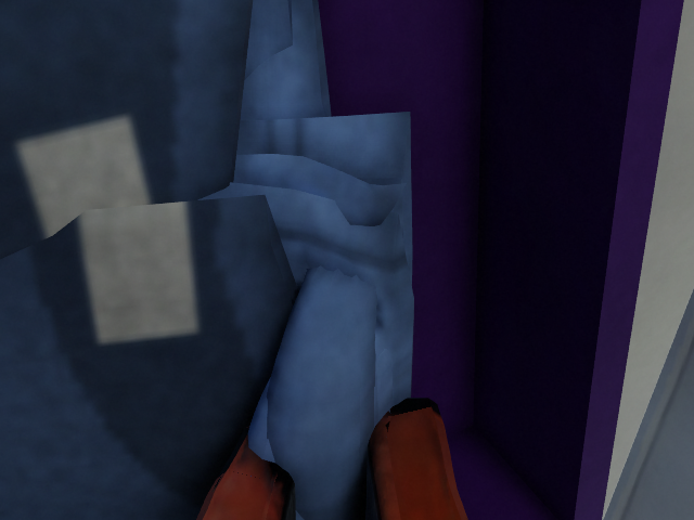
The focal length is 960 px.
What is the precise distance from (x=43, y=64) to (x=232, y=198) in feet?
0.085

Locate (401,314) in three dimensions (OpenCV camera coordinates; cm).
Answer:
(0.7, 0.7, 12.1)

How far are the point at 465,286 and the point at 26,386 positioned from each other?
0.094 m

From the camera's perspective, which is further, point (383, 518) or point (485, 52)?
point (485, 52)

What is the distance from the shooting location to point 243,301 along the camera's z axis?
0.393 feet

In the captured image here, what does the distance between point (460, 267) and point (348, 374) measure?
7.5cm

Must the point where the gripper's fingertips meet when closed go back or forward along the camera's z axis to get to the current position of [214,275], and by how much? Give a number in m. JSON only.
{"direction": "back", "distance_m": 0.020}

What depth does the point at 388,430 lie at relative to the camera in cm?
12.4

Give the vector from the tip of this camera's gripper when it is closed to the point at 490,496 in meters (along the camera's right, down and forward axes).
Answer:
(0.032, 0.023, 0.063)

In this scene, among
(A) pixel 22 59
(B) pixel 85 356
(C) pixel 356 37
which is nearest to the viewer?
(A) pixel 22 59

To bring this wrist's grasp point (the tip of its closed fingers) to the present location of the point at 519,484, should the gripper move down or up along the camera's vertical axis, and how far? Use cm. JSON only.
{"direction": "down", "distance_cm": 2.1}

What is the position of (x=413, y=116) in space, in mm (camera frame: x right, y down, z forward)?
(11, -24, 160)

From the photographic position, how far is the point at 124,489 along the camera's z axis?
0.442 ft

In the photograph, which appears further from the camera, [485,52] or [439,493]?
[485,52]

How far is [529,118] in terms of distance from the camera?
0.154 m

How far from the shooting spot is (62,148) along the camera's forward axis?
10.5 cm

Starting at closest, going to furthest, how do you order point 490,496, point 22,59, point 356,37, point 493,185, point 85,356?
point 22,59
point 85,356
point 356,37
point 493,185
point 490,496

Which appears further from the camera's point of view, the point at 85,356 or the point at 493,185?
the point at 493,185

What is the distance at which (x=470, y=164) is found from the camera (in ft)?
0.566

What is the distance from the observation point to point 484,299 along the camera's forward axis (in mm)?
190

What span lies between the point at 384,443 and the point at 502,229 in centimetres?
6.5

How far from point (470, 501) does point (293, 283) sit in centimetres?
9.7

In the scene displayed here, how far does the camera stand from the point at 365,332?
117 mm

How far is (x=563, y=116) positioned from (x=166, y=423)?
0.244 ft

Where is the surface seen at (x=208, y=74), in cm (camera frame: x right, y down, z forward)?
(-1.5, -2.1, 10.7)

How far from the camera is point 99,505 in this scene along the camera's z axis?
13.6 cm

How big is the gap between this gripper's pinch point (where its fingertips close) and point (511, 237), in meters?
0.057
